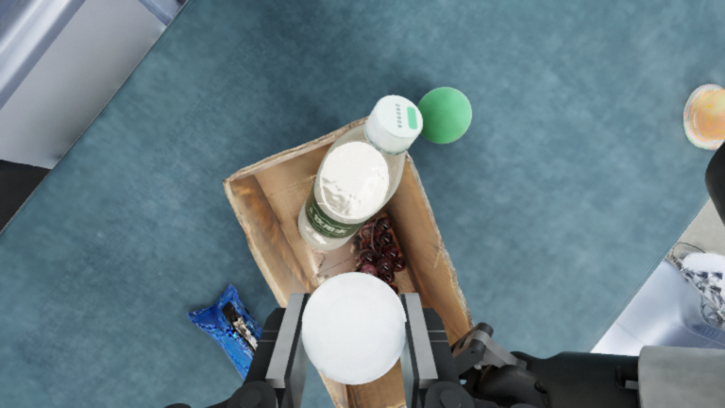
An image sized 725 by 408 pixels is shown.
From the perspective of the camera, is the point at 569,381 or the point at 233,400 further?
the point at 569,381

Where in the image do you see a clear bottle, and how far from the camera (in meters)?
(327, 223), 0.310 meters

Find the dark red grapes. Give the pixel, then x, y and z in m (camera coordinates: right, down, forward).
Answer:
(380, 239), at (0.022, 0.042, 0.403)

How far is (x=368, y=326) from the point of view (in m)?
0.11

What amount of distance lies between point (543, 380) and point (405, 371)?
0.15 m

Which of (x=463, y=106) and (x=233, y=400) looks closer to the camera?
(x=233, y=400)

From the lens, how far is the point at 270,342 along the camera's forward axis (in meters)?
0.11

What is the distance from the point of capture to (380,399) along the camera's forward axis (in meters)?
0.31

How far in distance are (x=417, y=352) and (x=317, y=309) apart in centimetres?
3.5

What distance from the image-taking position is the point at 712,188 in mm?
146

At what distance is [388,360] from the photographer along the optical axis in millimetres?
108

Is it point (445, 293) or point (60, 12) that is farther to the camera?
point (60, 12)

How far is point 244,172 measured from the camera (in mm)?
246

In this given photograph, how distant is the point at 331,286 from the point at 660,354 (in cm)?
19.6

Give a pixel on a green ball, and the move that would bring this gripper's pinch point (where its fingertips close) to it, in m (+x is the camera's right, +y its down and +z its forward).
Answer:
(449, 126), offset (0.098, -0.129, 0.248)

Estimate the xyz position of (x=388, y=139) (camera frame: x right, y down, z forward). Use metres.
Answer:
(0.016, -0.039, 0.208)

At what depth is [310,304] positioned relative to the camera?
11.3 cm

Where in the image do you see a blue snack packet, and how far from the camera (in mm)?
[220,325], 389 mm

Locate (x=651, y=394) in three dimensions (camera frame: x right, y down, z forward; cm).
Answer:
(14.6, 9.6, 17.2)

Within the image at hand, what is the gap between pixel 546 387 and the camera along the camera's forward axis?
21.0 centimetres

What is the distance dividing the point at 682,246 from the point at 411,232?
1748 mm
